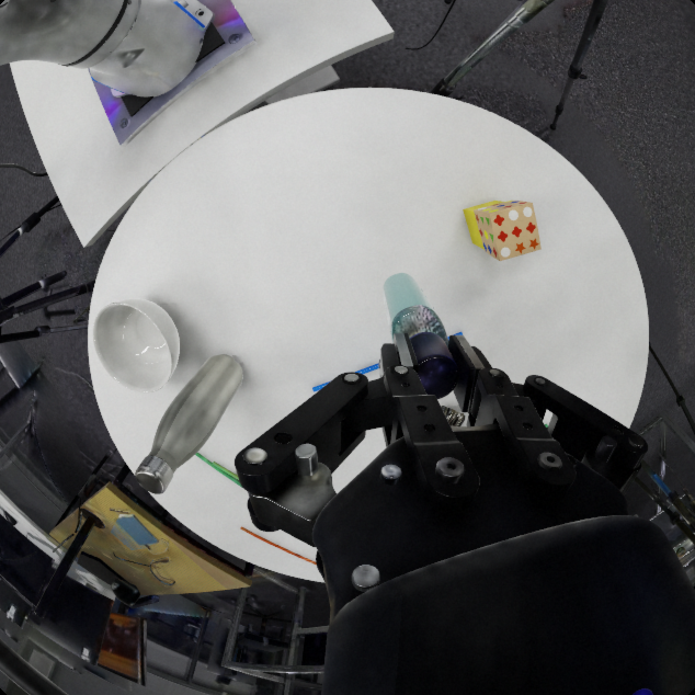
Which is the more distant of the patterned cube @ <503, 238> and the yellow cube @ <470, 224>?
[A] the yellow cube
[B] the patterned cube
A

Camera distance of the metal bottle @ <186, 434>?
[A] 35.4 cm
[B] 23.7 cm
A

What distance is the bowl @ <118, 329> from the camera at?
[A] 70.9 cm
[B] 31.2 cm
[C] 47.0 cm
C

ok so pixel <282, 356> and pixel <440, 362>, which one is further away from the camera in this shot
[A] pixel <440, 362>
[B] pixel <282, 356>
B

